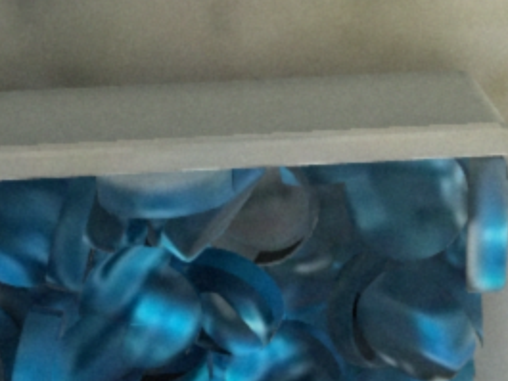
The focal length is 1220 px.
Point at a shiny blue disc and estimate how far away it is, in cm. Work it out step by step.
Location: (257, 307)
Opposite edges: (201, 252), (279, 325)
Size in pixels = sqrt((279 - 201)**2 + (325 - 252)**2) = 107 px
Physical size ~ 1.4 cm
Distance = focal length * physical size / size in pixels = 1220 * 1.4 / 107 = 16.0 cm
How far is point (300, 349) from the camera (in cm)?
16.2
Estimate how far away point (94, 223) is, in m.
0.147
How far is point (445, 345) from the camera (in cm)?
15.3
